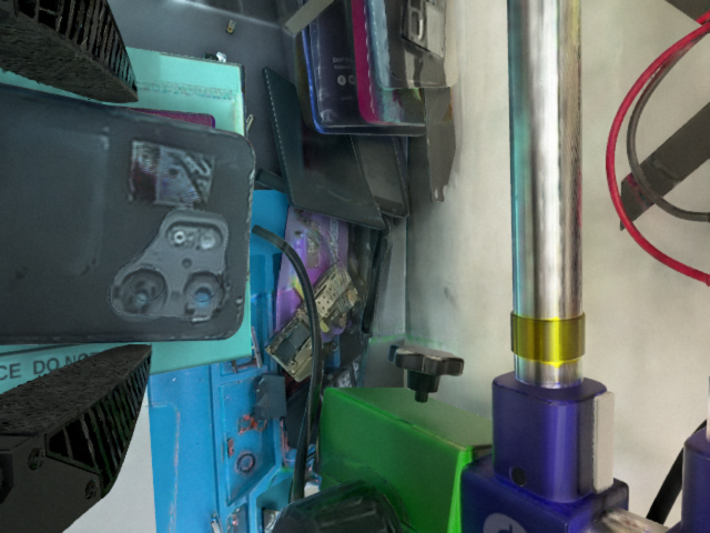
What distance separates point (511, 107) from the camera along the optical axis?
0.683ft

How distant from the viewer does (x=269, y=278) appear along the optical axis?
0.360 meters

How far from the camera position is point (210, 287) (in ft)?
0.667

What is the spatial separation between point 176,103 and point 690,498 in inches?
9.02

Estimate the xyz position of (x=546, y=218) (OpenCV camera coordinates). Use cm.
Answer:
(6.8, -1.7, 20.4)

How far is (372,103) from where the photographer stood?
322 millimetres

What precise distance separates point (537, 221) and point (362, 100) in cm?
15.7

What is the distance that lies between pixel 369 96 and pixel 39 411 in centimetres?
24.3

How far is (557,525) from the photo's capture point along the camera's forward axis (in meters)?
0.197

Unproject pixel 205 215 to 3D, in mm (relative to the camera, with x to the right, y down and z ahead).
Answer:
(-52, -18, 200)

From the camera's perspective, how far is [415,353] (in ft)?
0.896

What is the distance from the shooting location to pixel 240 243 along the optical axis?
0.209 metres

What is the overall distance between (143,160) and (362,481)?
0.169 meters

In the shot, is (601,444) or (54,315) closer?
(54,315)

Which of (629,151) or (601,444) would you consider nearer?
(601,444)

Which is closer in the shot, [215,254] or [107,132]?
[107,132]

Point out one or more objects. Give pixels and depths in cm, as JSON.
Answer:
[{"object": "pink phone", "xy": [383, 99], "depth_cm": 32.6}, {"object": "black rectangular slab", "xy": [328, 179], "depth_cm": 37.4}, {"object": "gold circuit board", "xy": [294, 342], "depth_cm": 36.7}, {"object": "light blue phone", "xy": [379, 32], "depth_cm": 31.6}]

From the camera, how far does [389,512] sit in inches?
9.72
